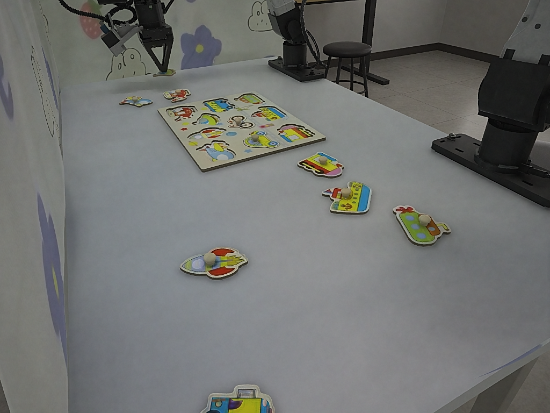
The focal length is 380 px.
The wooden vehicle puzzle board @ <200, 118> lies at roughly 29.2 in from the camera.
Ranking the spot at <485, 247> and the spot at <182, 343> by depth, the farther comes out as the spot at <485, 247>.
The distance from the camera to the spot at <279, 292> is 14.4 in.
